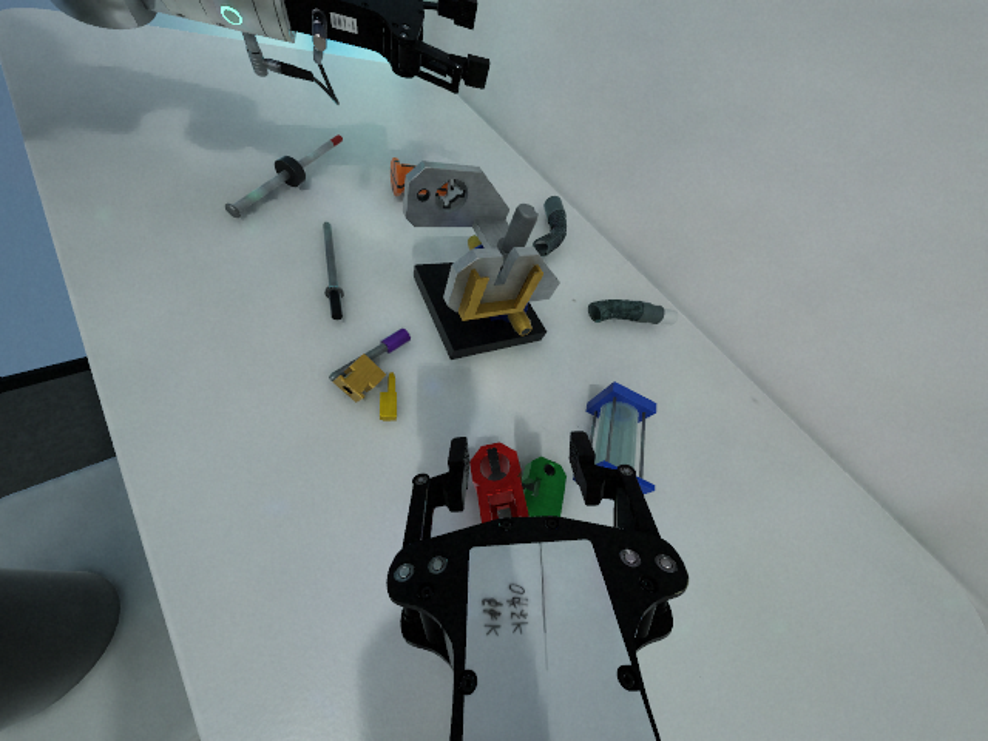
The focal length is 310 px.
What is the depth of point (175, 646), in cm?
16.0
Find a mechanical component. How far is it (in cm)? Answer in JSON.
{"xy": [466, 303], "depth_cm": 22.4}
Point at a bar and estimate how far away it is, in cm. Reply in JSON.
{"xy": [334, 303], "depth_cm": 27.8}
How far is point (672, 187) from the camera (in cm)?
44.0
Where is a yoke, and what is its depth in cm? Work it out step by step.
Position in the image: (487, 454)
Edges: (491, 444), (502, 509)
Span in the image = sqrt((502 - 491)**2 + (509 - 444)**2) = 66 px
Real span ~ 4.8 cm
Depth = focal length * real span / span in the image = 310 * 4.8 / 66 = 22.5 cm
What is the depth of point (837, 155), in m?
0.32
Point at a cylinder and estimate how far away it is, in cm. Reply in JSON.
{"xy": [609, 403], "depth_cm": 29.6}
